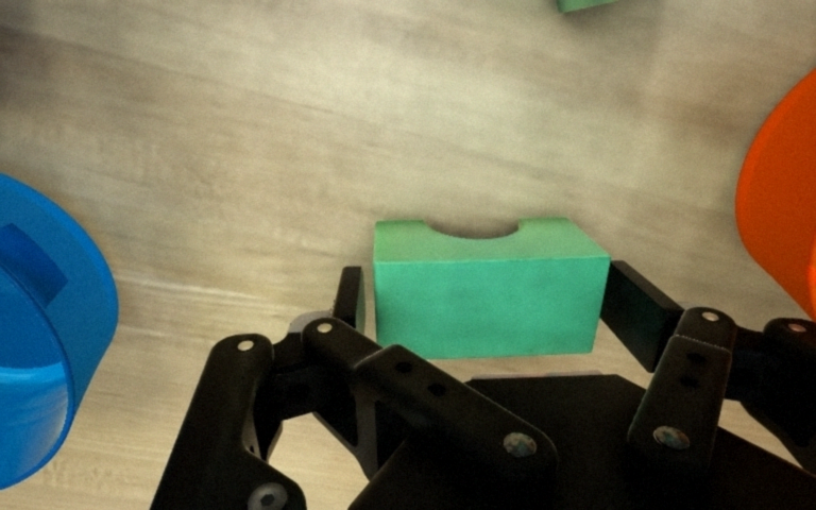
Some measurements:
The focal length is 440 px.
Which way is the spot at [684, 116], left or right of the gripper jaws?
Right.
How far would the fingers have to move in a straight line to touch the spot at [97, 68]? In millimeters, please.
147 millimeters.
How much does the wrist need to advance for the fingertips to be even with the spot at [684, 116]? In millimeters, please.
7 millimeters.
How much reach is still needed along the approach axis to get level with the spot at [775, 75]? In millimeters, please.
7 millimeters.
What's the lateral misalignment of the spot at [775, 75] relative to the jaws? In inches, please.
Right by 4 inches.
